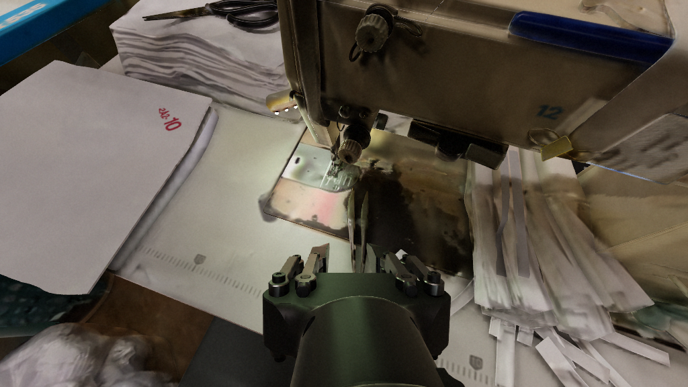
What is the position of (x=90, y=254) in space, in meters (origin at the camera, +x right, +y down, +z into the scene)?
(-0.266, 0.064, 0.244)

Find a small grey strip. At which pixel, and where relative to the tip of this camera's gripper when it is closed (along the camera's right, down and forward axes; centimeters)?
(515,189), offset (18.3, -5.6, 2.2)

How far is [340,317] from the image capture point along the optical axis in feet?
0.257

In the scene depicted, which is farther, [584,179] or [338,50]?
[584,179]

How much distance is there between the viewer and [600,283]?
0.208 metres

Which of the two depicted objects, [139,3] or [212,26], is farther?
[139,3]

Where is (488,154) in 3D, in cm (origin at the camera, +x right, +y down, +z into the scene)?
(9.0, -2.4, 14.6)

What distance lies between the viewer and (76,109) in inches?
13.56

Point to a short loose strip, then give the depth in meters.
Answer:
(584, 357), 0.217 meters

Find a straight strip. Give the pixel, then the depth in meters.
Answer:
[504, 371], 0.213 meters

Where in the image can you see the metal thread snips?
(353, 243)

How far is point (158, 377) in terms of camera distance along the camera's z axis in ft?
2.371

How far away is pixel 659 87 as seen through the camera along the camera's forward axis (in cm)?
10.1

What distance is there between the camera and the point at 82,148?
1.018ft

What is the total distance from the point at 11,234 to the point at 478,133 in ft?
1.536

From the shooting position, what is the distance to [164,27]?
0.378m

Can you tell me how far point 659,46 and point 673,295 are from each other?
28.0 centimetres

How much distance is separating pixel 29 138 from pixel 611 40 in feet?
1.918

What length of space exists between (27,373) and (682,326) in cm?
122.9

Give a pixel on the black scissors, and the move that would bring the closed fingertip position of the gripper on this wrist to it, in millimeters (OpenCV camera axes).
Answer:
[240, 12], offset (-171, -344, 143)

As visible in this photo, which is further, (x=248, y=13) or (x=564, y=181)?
(x=248, y=13)

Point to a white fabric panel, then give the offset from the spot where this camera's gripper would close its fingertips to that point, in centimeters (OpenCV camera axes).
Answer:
(62, 197), offset (-33.8, -4.8, 4.4)

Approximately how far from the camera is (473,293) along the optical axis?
0.787 ft
